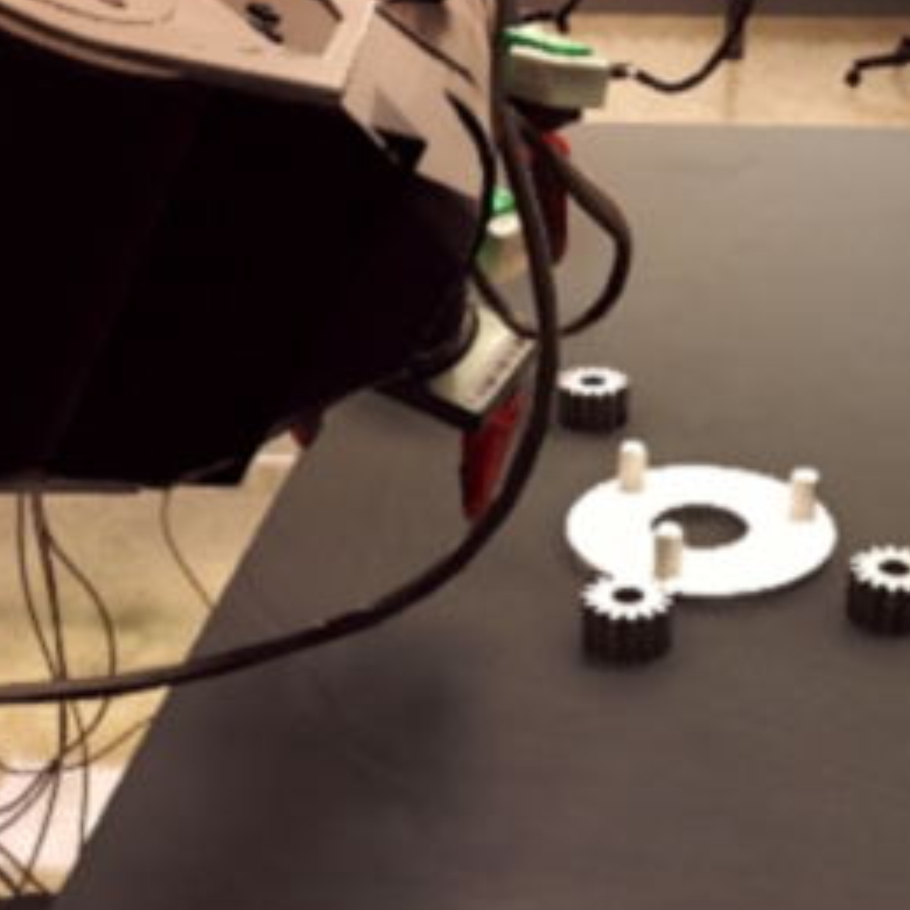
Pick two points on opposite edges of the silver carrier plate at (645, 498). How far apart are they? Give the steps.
True size ≈ 13.9 cm
Edges: (570, 508), (832, 551)
Apparent size = √((832 − 570)² + (551 − 508)²) = 266 px
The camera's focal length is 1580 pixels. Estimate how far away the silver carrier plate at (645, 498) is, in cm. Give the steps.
Distance from the camera = focal length × true size ÷ apparent size = 1580 × 13.9 ÷ 266 = 82.6 cm
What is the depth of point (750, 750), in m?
0.666
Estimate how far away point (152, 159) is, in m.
0.233
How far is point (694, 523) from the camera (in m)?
0.836
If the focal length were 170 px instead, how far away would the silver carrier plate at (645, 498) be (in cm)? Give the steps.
Distance from the camera = focal length × true size ÷ apparent size = 170 × 13.9 ÷ 266 = 8.9 cm
